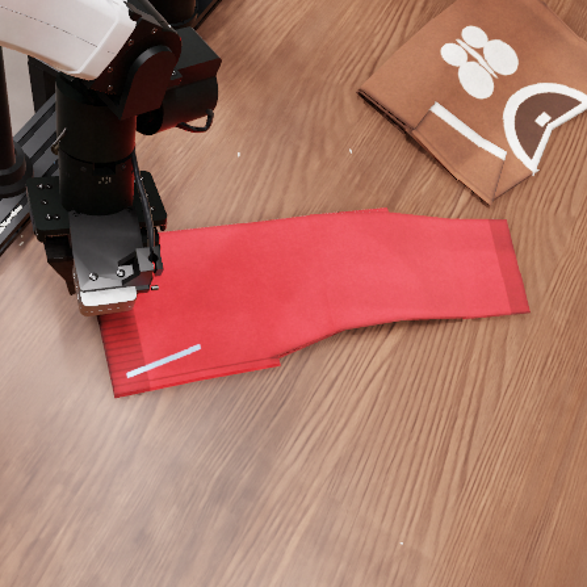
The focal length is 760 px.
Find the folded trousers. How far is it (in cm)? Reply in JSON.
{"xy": [304, 292], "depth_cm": 76.1}
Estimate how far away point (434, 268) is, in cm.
81.3
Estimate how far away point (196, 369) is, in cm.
70.5
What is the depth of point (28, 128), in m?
0.748
